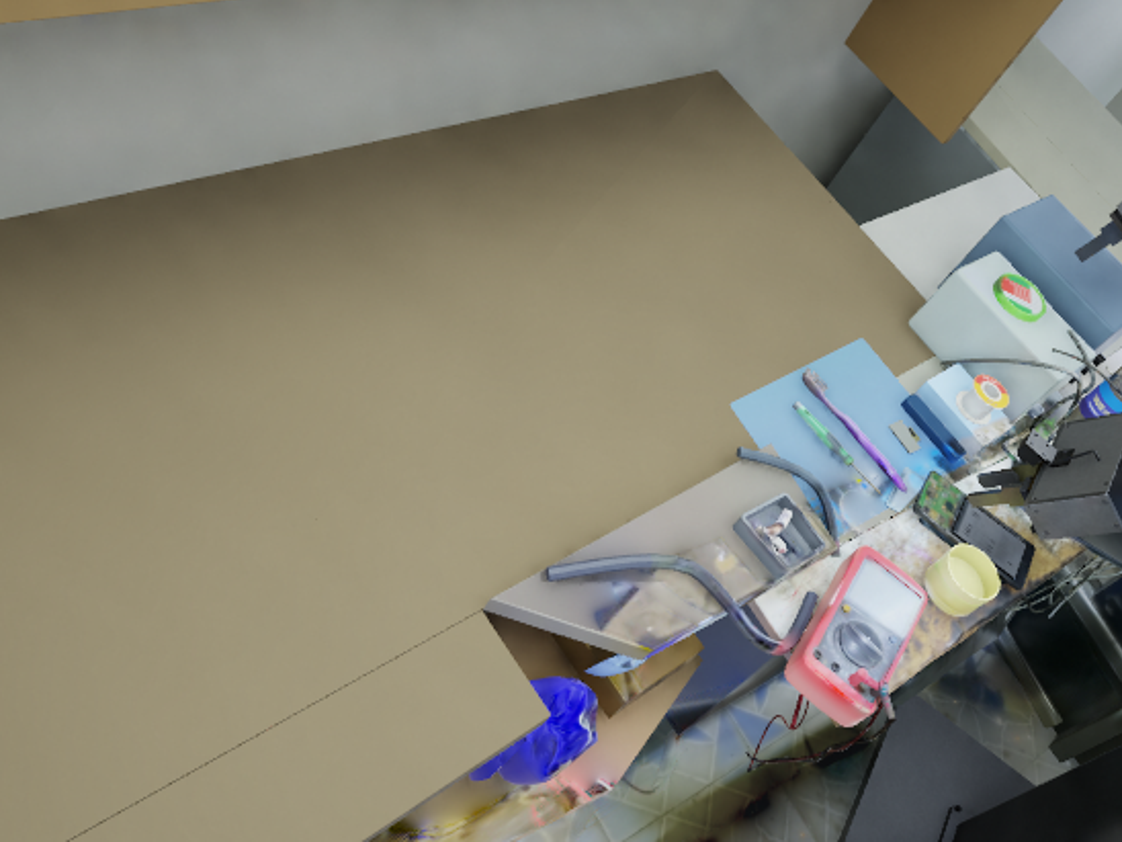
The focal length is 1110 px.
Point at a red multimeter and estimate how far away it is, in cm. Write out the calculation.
Pixel: (860, 601)
Edge pixels: (814, 614), (899, 659)
Size in the image = sqrt((899 - 814)^2 + (659 - 614)^2) = 96 px
Real size ≈ 9.0 cm
Depth = focal length * real size / size in the image = 1110 * 9.0 / 96 = 104.1 cm
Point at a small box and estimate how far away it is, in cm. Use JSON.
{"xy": [930, 390], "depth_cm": 136.5}
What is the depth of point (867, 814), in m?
1.787
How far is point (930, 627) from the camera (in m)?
1.165
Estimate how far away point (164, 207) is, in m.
1.106
